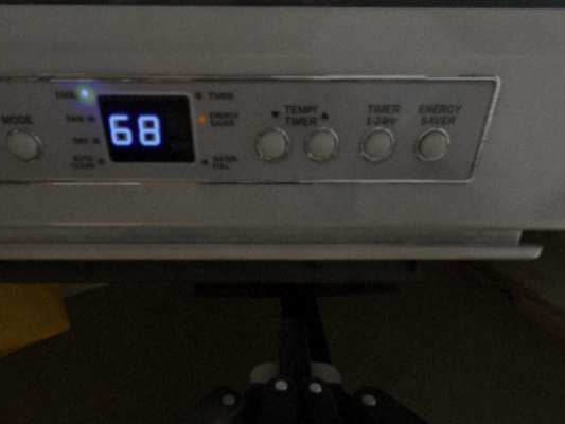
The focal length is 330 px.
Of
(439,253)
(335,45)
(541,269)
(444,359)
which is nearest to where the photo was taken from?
(335,45)

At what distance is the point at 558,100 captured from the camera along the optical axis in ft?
0.474

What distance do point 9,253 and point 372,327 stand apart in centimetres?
110.2

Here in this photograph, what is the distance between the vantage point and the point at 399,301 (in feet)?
3.586

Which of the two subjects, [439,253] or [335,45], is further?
[439,253]

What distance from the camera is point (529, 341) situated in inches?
44.92

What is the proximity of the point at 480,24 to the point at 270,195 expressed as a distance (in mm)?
113

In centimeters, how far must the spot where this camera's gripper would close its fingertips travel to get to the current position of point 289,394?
5.0

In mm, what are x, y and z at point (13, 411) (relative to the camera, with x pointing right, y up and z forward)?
(-971, -720, 1163)

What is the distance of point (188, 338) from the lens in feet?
3.638

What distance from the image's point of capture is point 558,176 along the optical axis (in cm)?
16.0

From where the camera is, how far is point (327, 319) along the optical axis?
3.619 ft

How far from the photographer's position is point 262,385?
0.125m

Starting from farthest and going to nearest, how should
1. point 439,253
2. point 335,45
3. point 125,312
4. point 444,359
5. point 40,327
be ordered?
point 444,359 → point 125,312 → point 40,327 → point 439,253 → point 335,45

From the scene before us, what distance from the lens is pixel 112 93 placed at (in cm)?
13.9

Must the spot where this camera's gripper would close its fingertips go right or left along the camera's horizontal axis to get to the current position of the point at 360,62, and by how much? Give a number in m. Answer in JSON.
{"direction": "right", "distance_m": 0.028}

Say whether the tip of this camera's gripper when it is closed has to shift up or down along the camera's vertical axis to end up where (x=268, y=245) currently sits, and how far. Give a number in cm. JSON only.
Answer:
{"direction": "up", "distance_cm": 4.4}

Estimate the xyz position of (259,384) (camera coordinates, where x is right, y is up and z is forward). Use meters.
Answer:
(-0.009, -0.067, 0.126)

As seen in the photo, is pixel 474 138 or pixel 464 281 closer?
pixel 474 138

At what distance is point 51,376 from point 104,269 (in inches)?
47.86

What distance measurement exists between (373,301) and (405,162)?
1021 mm

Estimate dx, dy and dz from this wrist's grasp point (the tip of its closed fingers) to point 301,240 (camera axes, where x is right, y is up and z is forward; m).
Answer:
(0.006, 0.046, 0.030)

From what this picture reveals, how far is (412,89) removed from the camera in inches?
5.54

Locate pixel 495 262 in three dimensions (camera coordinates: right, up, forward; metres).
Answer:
(0.211, -0.050, 0.324)

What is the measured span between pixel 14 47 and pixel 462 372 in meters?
1.429

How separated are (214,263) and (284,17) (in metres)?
0.191

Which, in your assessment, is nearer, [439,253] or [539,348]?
[439,253]
